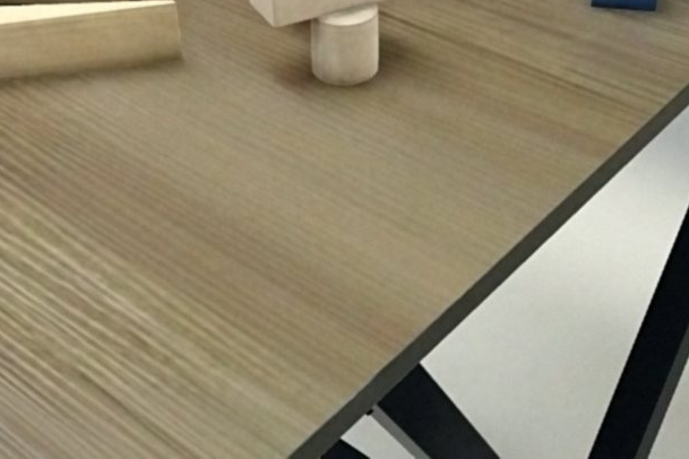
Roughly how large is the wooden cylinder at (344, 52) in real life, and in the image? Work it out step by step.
Real size ≈ 3.2 cm
Edge pixels: (344, 10), (344, 84)
Apparent size = 84 - 10 = 74 px
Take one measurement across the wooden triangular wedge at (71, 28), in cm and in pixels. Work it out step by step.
Real size ≈ 3.1 cm
Edge pixels: (69, 3), (77, 72)
Apparent size = sqrt((77 - 69)^2 + (72 - 3)^2) = 69 px
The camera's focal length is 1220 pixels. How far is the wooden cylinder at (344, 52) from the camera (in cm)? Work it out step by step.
Distance = focal length * real size / apparent size = 1220 * 3.2 / 74 = 52.8 cm
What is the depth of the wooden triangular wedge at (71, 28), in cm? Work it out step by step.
Distance = focal length * real size / apparent size = 1220 * 3.1 / 69 = 54.8 cm
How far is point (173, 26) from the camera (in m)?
0.538
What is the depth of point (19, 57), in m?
0.536
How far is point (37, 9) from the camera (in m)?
0.534
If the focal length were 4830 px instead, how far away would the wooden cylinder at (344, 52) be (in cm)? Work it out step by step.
Distance = focal length * real size / apparent size = 4830 * 3.2 / 74 = 208.9 cm
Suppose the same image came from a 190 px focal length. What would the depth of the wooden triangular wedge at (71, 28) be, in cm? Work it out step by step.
Distance = focal length * real size / apparent size = 190 * 3.1 / 69 = 8.5 cm
